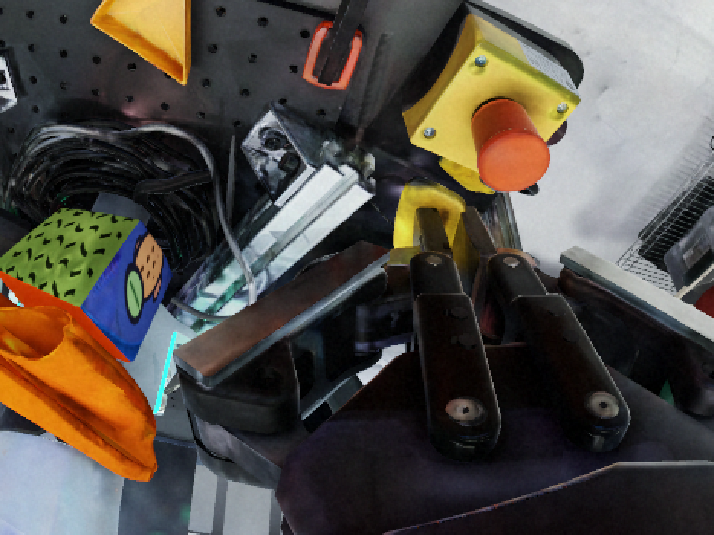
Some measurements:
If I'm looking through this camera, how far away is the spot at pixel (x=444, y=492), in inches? approx. 2.7in
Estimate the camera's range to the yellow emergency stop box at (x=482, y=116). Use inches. approx. 9.5in
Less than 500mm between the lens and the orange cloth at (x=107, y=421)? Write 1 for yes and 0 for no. 1
